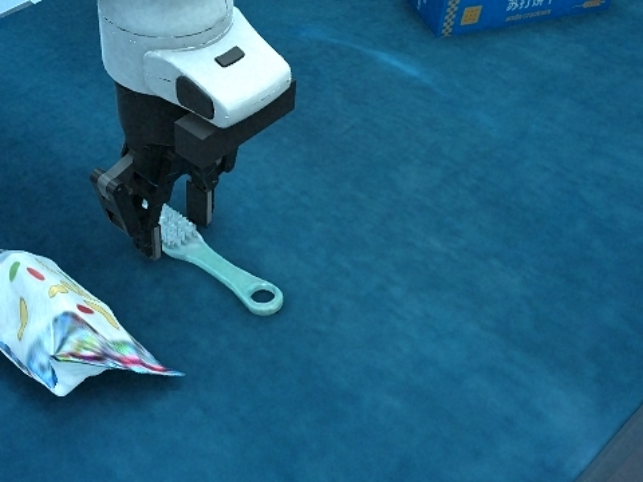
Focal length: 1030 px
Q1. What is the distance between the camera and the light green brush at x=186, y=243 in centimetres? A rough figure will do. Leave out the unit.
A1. 81

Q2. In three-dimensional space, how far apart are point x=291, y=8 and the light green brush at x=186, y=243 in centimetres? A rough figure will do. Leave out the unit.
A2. 36

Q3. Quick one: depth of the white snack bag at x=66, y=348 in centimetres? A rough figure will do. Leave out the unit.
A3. 66

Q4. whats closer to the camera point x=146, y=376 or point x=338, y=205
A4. point x=146, y=376

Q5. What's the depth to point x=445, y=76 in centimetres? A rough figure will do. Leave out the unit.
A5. 100

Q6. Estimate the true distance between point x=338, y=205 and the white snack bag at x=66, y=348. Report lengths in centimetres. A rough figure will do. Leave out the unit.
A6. 29

